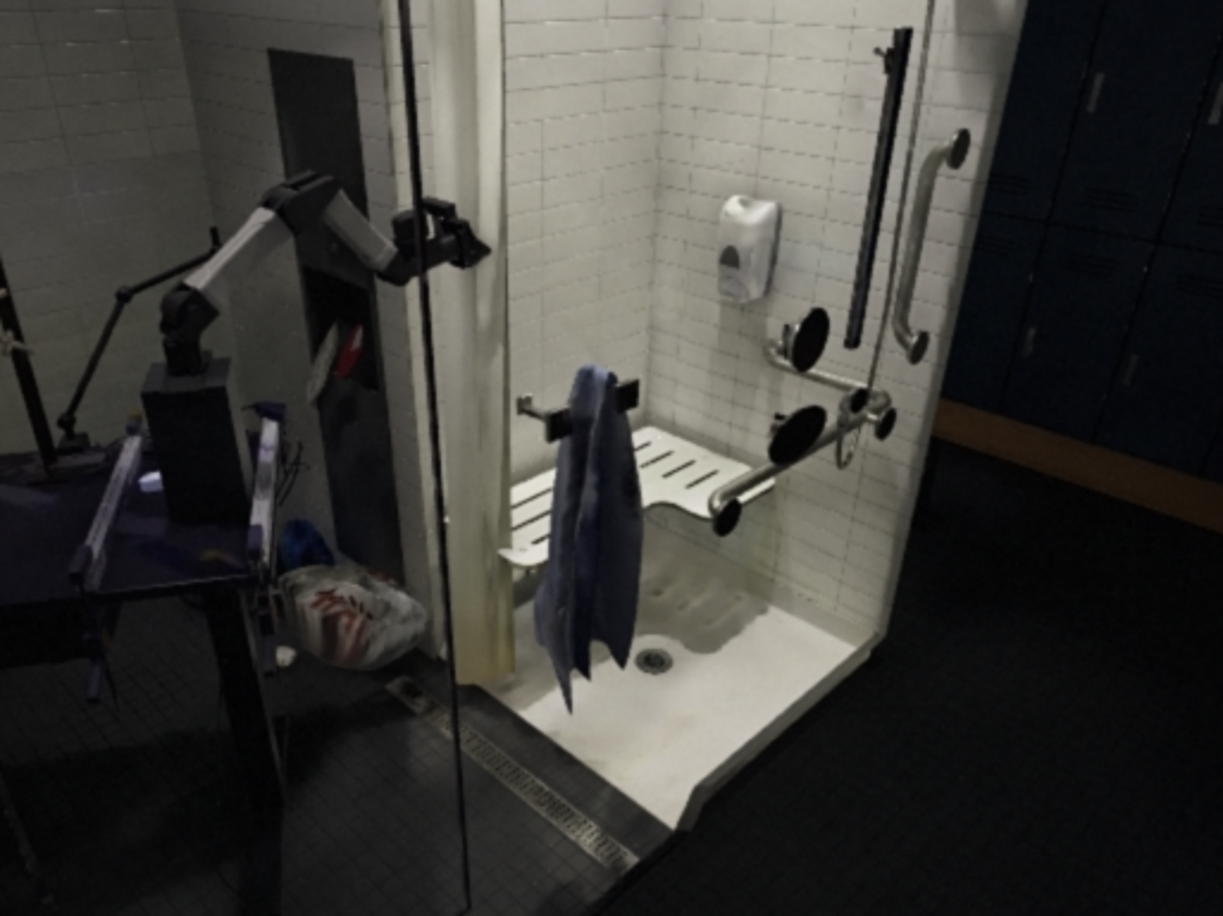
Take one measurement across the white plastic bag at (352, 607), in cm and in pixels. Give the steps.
True span ≈ 29.7 cm
Endpoints: (352, 565), (352, 667)
Apparent span = 667 - 565 = 102 px
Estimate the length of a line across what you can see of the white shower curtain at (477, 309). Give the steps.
True span ≈ 15.4 cm
Endpoints: (441, 311), (507, 309)
Apparent span = √((507 - 441)² + (311 - 309)²) = 66 px
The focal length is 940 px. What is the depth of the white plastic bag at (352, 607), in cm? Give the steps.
Depth = focal length · true span / apparent span = 940 · 29.7 / 102 = 273.7 cm
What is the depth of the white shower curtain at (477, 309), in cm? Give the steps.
Depth = focal length · true span / apparent span = 940 · 15.4 / 66 = 219.3 cm
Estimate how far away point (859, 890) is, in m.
2.158
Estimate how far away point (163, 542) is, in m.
1.662
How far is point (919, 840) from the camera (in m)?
2.283
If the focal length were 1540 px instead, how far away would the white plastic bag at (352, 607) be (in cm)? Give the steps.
Depth = focal length · true span / apparent span = 1540 · 29.7 / 102 = 448.4 cm
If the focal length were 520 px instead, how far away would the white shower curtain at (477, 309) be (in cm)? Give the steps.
Depth = focal length · true span / apparent span = 520 · 15.4 / 66 = 121.3 cm
